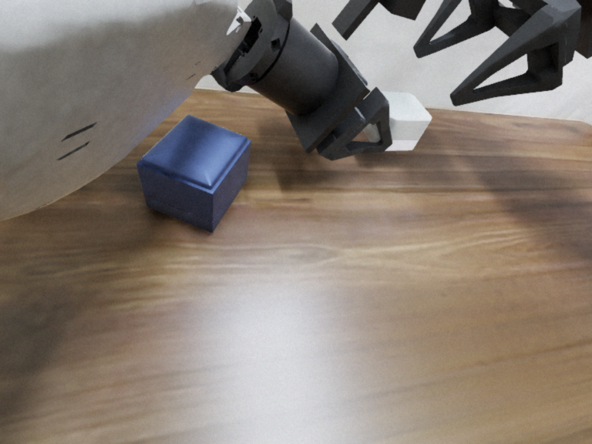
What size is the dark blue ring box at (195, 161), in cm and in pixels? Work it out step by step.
True size ~ 7.9 cm
Endpoints: (173, 217), (211, 122)
Apparent size = sqrt((211 - 173)**2 + (217 - 122)**2) = 102 px
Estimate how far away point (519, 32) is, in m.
0.228
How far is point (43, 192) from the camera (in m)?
0.101
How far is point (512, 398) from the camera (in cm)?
22.0
